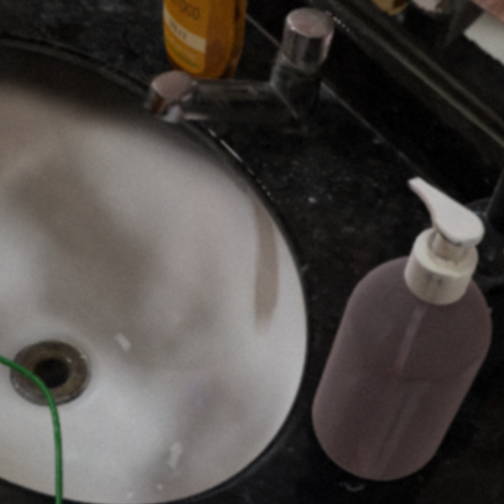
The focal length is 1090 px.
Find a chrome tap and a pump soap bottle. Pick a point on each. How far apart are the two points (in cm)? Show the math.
Chrome tap: at (279, 95), depth ≈ 72.4 cm
Pump soap bottle: at (431, 356), depth ≈ 50.2 cm
Gap in the image plane ≈ 17.8 cm
Depth gap = 72.4 - 50.2 = 22.2 cm
Total distance = √(gap in the image plane² + depth gap²) = √(17.8² + 22.2²) = 28.5 cm
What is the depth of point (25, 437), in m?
0.758
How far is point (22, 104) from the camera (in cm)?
82.7
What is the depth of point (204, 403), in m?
0.762
